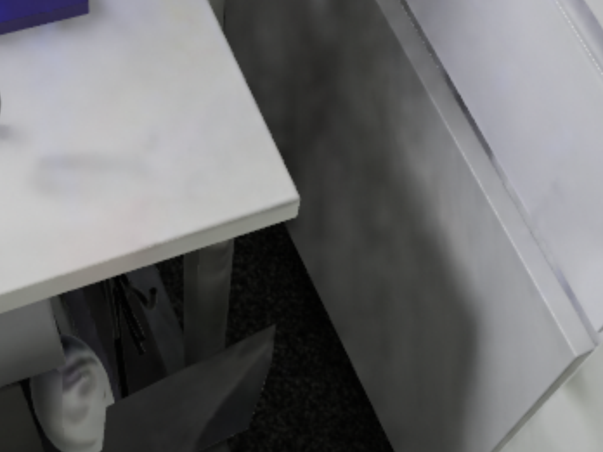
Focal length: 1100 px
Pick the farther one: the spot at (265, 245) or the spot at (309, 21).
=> The spot at (265, 245)
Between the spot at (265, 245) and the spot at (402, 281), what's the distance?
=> 0.474 m
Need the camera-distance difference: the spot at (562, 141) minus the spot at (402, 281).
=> -0.356 m
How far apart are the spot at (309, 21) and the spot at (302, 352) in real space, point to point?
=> 0.517 m
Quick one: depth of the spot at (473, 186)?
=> 0.799 m
